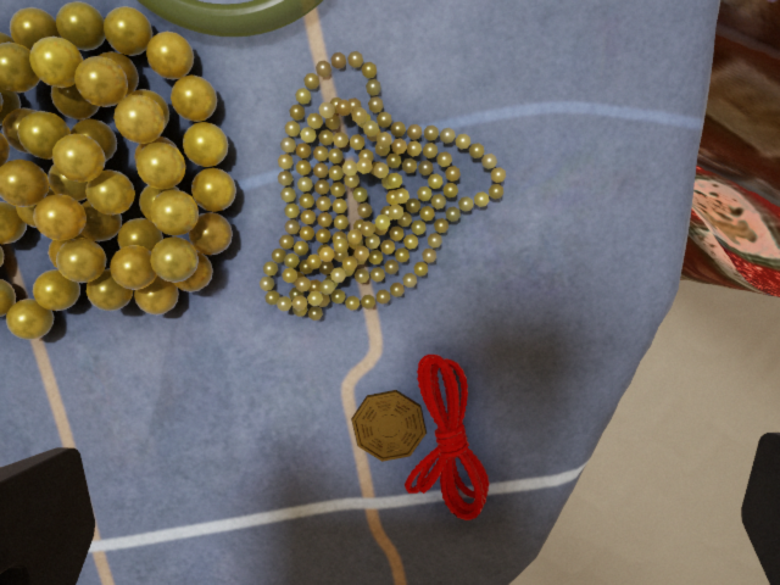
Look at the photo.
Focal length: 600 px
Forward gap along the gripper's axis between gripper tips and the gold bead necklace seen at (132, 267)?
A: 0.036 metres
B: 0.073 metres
B
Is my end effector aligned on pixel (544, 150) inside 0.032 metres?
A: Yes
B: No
B
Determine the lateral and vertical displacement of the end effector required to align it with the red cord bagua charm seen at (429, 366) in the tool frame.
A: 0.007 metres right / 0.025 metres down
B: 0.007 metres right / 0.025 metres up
A
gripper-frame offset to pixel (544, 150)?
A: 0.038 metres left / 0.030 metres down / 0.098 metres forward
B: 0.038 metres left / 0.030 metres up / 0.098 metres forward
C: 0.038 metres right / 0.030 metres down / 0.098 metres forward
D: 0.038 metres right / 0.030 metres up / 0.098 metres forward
D
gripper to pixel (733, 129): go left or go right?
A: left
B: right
B
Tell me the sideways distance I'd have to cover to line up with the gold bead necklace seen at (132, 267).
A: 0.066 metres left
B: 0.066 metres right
A
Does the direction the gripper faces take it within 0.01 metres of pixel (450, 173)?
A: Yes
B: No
B
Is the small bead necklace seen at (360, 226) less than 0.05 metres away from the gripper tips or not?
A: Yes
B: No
B
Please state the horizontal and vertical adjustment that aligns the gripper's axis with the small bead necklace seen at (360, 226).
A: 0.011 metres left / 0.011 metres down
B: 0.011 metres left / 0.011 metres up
B
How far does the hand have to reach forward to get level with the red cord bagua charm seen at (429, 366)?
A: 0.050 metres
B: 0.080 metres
B
